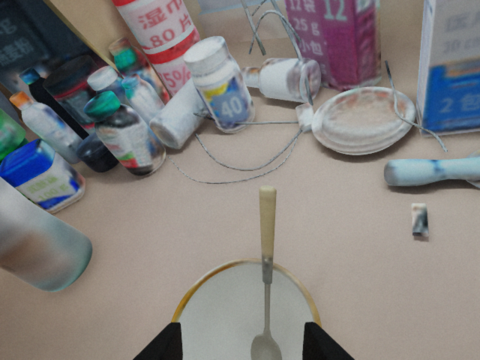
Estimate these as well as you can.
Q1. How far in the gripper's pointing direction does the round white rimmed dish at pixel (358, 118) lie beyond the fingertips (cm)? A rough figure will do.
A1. 26 centimetres more.

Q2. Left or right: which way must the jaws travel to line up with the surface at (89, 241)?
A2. Left, as far as I can tell.

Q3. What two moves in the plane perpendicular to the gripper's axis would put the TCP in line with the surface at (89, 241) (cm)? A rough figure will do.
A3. To line the gripper up with the surface at (89, 241) in its own frame, it should move 18 centimetres to the left and 10 centimetres down.

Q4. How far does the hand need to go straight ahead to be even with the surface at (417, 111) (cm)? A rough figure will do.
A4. It's 23 centimetres.

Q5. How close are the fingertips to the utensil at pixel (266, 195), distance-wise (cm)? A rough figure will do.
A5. 8 centimetres from the fingertips.

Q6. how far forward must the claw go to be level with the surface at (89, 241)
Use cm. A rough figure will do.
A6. Around 24 centimetres to go.

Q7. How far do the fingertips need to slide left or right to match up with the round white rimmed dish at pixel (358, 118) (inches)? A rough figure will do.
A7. Roughly 5 inches to the right for the round white rimmed dish at pixel (358, 118).

